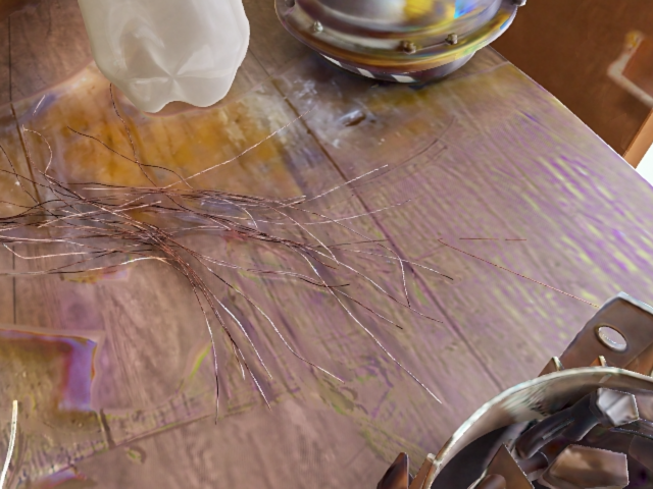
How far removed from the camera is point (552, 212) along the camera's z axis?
0.370 meters

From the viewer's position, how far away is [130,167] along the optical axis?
39.7cm

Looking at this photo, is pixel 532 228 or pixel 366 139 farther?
pixel 366 139

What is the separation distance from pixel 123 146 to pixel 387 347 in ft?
0.805

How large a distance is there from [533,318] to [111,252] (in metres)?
0.259

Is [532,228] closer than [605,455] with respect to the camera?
No

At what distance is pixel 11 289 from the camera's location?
33.9 cm

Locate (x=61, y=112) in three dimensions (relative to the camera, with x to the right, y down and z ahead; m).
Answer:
(-0.208, -0.104, 0.431)

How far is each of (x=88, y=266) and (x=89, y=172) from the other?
0.082 meters

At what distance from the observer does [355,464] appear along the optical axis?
280mm

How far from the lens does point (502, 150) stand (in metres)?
0.402

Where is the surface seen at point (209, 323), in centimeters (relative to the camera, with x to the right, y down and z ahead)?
(-6.9, 4.6, 32.5)

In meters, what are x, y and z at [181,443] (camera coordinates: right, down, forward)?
(-0.075, 0.103, 0.286)

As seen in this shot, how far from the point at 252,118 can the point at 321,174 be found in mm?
79

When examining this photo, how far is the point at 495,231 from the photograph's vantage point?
36.1cm

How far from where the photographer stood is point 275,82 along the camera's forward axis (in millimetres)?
448

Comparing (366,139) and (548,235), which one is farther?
(366,139)

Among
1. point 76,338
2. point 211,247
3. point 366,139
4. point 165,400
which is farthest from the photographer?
point 366,139

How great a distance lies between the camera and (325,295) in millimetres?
335

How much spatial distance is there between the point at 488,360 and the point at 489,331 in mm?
18

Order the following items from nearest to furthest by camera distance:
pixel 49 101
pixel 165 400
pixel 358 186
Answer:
pixel 165 400 < pixel 358 186 < pixel 49 101

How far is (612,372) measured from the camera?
0.159 m

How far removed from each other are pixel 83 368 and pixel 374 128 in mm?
257
